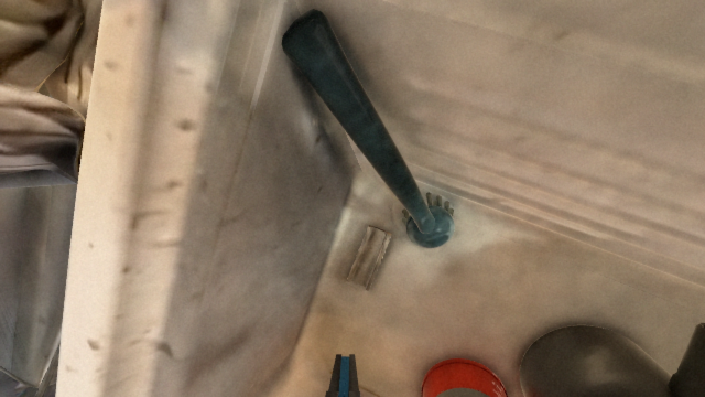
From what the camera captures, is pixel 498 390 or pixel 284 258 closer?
pixel 284 258

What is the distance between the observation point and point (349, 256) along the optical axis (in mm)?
380

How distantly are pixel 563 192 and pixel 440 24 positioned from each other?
155 millimetres

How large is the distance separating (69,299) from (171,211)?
6.7cm

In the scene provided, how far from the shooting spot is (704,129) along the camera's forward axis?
116 mm

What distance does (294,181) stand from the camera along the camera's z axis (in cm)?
21.3

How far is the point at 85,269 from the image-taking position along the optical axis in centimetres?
14.3

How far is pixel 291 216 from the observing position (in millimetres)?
231

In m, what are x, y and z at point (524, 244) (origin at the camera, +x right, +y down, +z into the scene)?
(0.196, 0.052, 0.335)

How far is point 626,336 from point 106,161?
1.588ft

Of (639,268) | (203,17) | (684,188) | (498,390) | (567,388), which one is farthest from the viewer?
(498,390)

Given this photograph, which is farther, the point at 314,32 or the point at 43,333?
the point at 43,333

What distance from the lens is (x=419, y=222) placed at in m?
0.293

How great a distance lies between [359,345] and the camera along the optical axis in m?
0.403

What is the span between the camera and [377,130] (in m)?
0.193

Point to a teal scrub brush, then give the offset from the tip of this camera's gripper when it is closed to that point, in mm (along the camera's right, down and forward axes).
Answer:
(334, 82), offset (-5, -174, -33)

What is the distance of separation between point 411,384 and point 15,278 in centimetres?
42.3

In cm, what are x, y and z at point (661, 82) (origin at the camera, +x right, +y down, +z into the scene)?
(11.0, -4.2, 10.5)
